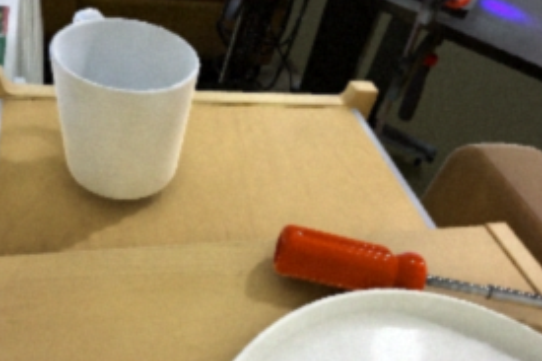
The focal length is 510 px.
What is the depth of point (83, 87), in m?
0.295
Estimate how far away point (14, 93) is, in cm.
43.1
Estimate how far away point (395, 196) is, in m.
0.447
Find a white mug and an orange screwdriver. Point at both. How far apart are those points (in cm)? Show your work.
White mug: at (95, 73), depth ≈ 37.0 cm
Orange screwdriver: at (361, 269), depth ≈ 29.0 cm
Offset across the image ≈ 22.1 cm
Depth offset = 37.0 - 29.0 = 8.0 cm
Distance = √(offset across the image² + depth offset²) = √(22.1² + 8.0²) = 23.5 cm
